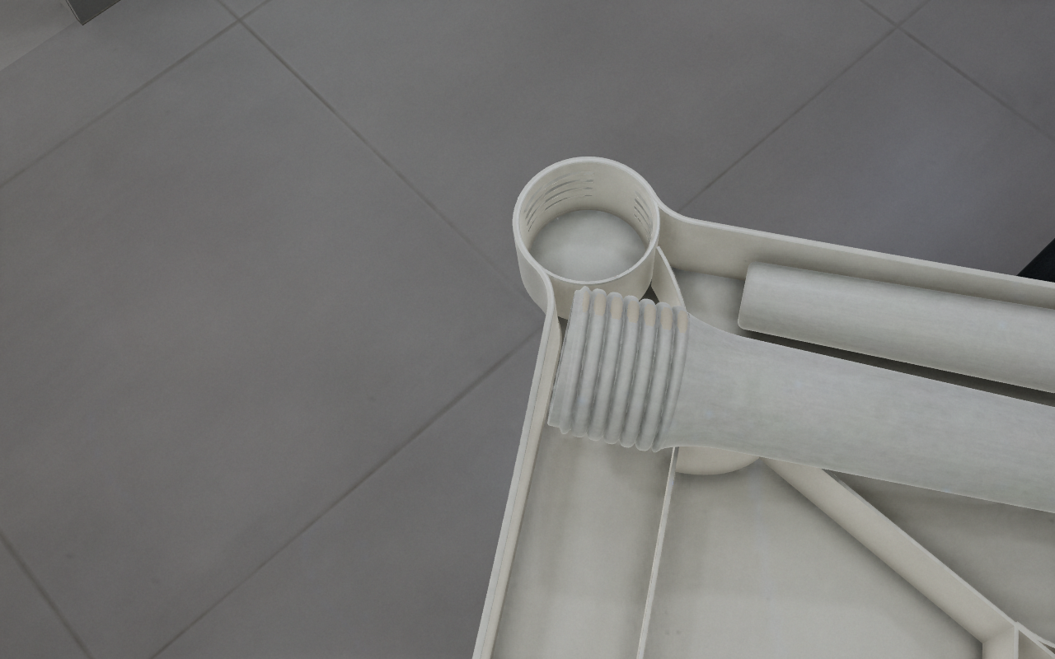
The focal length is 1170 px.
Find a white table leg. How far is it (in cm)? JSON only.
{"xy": [929, 321], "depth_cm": 45.1}
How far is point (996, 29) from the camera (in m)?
1.490
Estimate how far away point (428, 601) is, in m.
1.212
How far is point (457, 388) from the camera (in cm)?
131.2
